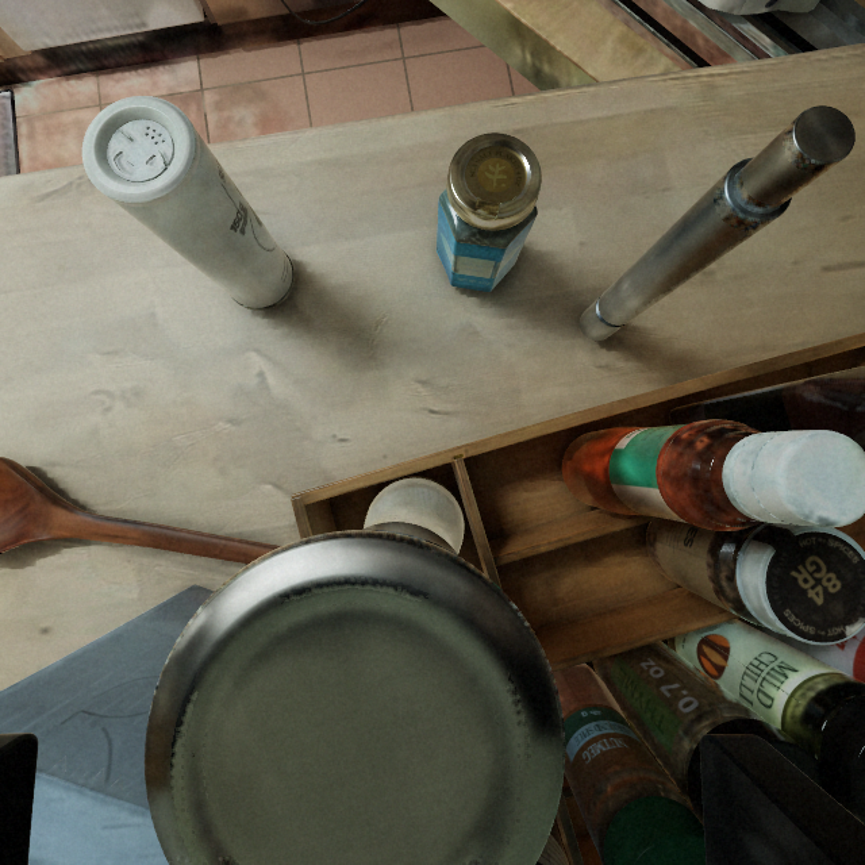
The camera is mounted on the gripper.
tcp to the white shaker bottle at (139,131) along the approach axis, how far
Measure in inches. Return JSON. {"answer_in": 3.3}
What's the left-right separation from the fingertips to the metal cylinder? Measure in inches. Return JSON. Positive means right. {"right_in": 4.6}
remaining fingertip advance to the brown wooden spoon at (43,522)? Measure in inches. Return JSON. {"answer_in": 7.1}
